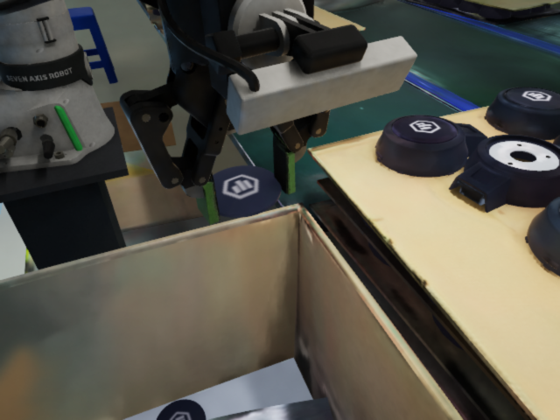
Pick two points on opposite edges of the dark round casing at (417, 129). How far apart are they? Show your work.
Real size ≈ 6.5 cm
Edges: (392, 129), (456, 129)
Size in the image = 456 − 392 = 64 px
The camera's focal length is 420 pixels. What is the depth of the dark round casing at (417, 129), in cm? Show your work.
Distance from the camera = focal length × real size ÷ size in the image = 420 × 6.5 ÷ 64 = 42.7 cm
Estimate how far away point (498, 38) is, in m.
1.114
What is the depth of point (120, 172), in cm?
62.5
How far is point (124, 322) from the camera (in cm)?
44.8
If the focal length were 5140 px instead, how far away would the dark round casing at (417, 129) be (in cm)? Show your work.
Distance from the camera = focal length × real size ÷ size in the image = 5140 × 6.5 ÷ 64 = 522.0 cm
